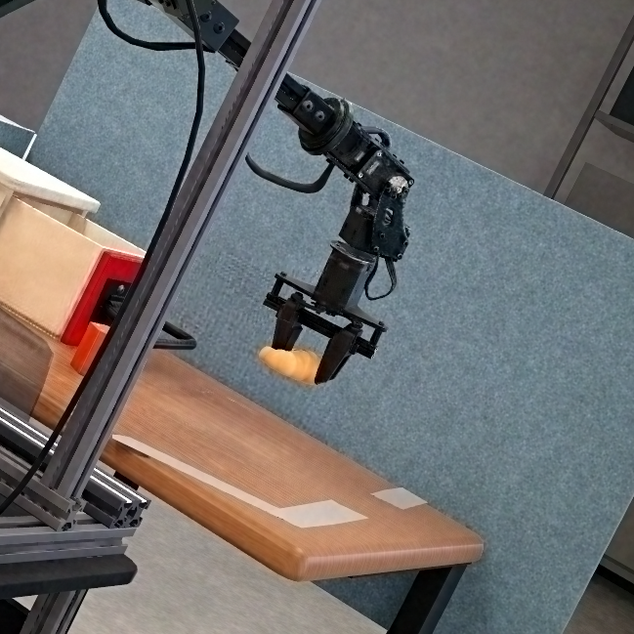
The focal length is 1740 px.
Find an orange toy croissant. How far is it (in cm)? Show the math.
Position in the image: (297, 365)
Edges: (260, 350), (317, 370)
Span in the image = √((317 − 260)² + (370 − 350)²) = 60 px
Actual span ≈ 4.8 cm
Depth = focal length × actual span / span in the image = 1740 × 4.8 / 60 = 139.2 cm
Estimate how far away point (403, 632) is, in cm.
149.4
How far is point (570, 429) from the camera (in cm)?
150.7
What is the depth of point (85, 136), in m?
1.759
